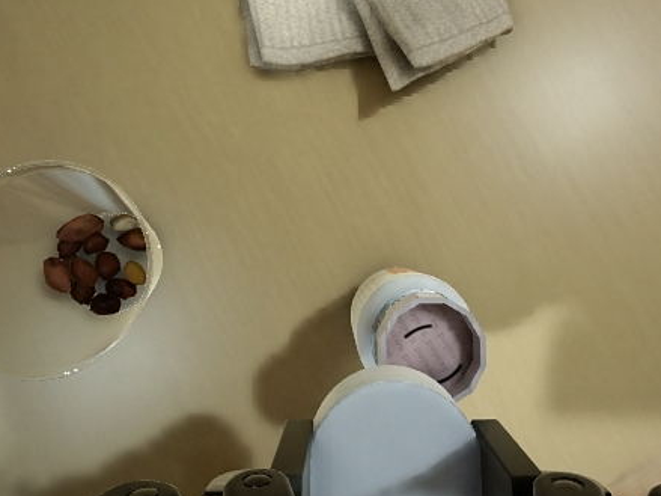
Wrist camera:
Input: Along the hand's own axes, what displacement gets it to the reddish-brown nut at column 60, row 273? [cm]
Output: left by 15.5 cm, up by 4.3 cm, forward by 11.3 cm
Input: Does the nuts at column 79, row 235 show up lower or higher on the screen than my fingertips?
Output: higher
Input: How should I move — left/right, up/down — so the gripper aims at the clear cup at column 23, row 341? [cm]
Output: left by 15.4 cm, up by 1.5 cm
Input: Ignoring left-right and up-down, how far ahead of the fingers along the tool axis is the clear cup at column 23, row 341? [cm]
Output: about 8.6 cm
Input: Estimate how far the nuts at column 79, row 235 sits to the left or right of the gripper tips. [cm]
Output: left by 14.9 cm
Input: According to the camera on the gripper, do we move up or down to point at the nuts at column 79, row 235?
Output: up
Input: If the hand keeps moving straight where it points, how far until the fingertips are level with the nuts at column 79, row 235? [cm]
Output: about 11.7 cm
